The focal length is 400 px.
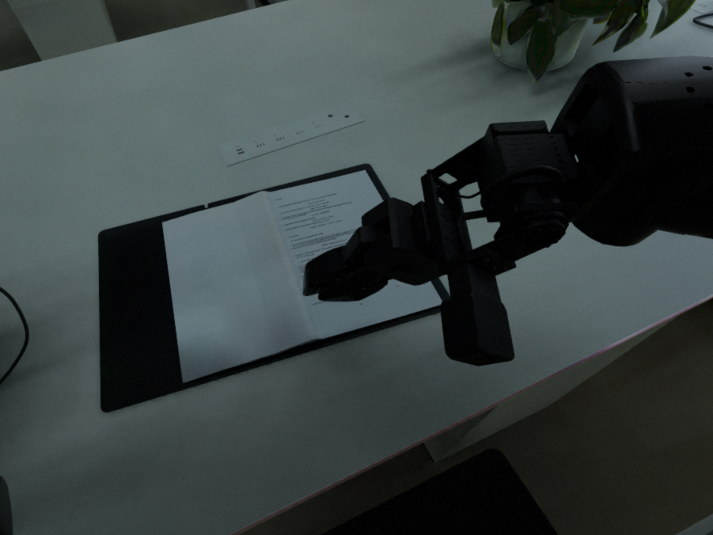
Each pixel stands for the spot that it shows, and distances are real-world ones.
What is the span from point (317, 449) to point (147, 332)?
0.287 meters

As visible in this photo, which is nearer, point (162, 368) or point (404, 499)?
point (162, 368)

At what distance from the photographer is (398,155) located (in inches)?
30.81

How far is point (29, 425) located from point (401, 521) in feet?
2.245

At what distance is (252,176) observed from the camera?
2.421 ft

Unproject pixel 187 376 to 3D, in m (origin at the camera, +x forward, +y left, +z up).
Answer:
(0.503, 0.222, -0.143)

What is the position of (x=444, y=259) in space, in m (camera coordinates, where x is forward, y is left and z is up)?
(0.338, -0.068, 0.006)

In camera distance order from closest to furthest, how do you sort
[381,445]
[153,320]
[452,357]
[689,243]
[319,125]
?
[452,357] < [381,445] < [153,320] < [689,243] < [319,125]

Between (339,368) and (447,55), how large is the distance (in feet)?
2.675

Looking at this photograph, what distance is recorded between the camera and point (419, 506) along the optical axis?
2.725ft

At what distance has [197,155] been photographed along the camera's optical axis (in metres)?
0.768

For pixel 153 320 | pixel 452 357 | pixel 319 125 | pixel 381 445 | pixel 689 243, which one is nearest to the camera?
pixel 452 357

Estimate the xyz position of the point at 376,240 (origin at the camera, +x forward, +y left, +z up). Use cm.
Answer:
(37.8, -1.6, 2.5)

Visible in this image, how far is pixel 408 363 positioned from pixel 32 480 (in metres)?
0.478

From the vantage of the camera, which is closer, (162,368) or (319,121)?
(162,368)

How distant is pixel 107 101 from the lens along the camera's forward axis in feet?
2.848

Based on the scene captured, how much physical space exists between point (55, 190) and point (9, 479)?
0.512 meters

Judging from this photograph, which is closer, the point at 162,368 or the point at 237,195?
the point at 162,368

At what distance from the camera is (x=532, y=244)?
0.318 metres

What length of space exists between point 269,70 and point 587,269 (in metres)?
0.782

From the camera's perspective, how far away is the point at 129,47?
101.1cm

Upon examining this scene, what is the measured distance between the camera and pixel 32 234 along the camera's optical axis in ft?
2.082

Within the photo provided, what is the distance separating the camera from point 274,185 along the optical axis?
72.5cm
